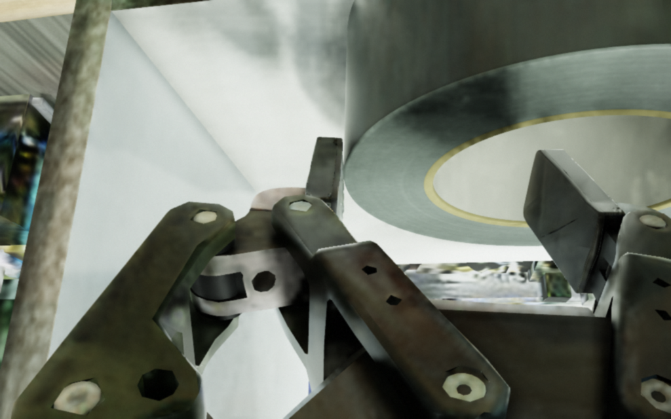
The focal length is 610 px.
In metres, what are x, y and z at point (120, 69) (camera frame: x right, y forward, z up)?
(-0.066, 0.187, 0.043)

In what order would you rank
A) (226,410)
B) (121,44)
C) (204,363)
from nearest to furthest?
(204,363)
(121,44)
(226,410)

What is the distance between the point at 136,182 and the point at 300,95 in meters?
0.068

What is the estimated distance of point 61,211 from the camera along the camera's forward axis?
16.2 cm

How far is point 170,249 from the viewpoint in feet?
0.357

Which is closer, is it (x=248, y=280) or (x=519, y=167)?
(x=248, y=280)

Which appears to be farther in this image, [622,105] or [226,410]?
[226,410]

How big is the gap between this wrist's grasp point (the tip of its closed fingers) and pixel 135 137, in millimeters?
94

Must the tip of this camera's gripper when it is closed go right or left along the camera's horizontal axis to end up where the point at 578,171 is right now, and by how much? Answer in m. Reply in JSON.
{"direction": "right", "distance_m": 0.033}

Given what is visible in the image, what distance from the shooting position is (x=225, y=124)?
0.816 ft

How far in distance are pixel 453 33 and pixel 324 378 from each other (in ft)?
0.251

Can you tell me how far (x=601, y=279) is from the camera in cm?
13.4

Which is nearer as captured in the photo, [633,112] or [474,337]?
[474,337]

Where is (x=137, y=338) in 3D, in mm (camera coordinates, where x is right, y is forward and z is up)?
(-28, 88, -19)

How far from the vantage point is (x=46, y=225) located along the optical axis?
161 millimetres

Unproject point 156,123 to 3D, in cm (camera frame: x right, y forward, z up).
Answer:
(-6.1, 21.0, 2.9)

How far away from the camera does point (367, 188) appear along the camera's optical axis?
0.599 ft

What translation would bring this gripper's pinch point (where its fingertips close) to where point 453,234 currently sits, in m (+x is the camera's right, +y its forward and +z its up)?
(0.014, 0.046, -0.020)

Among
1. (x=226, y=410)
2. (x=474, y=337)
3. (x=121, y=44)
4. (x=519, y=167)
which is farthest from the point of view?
(x=226, y=410)

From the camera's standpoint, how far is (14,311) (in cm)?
15.4

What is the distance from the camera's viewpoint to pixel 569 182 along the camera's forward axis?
0.482ft

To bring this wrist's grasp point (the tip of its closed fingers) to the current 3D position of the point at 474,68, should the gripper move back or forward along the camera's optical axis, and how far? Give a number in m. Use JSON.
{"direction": "back", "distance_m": 0.048}

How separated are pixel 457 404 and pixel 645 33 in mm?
82

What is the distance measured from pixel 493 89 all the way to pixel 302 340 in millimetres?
65

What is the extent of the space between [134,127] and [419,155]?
0.093m

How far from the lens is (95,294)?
169 mm

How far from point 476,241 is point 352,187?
6.8cm
